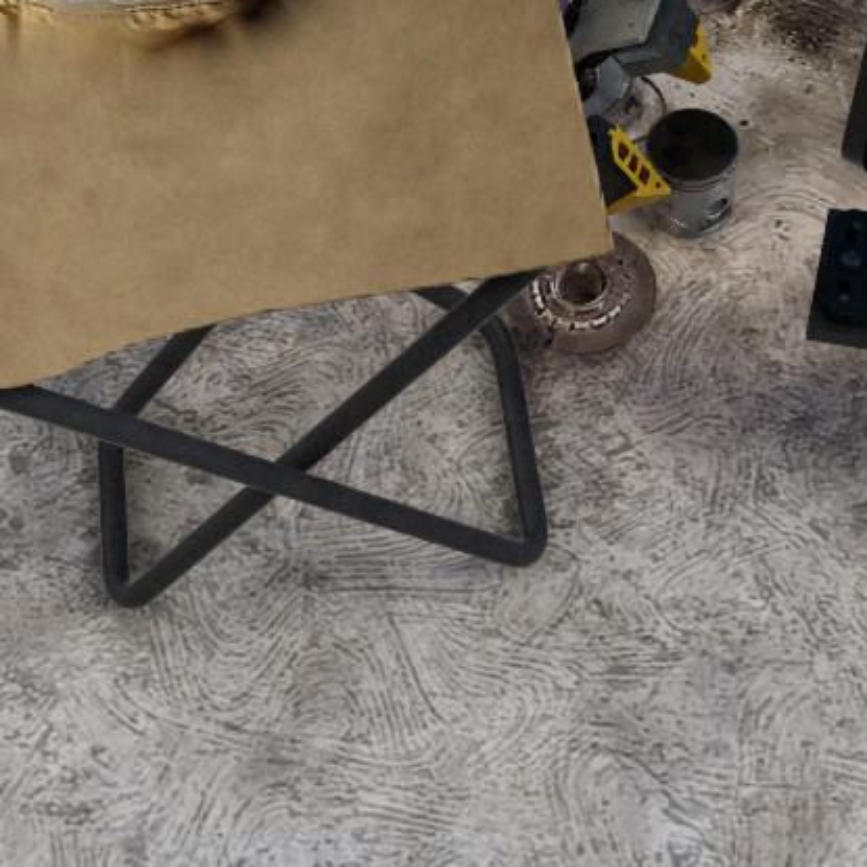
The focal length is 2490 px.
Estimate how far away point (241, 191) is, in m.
1.26
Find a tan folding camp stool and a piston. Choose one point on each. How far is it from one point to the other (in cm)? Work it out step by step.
Tan folding camp stool: pixel (443, 138), depth ≈ 125.0 cm
Piston: pixel (694, 195), depth ≈ 151.4 cm
Gap in the image plane ≈ 14.4 cm
Depth gap = 151.4 - 125.0 = 26.4 cm
Straight-line distance = sqrt(gap in the image plane^2 + depth gap^2) = sqrt(14.4^2 + 26.4^2) = 30.1 cm
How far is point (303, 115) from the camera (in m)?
1.29
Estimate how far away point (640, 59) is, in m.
1.42
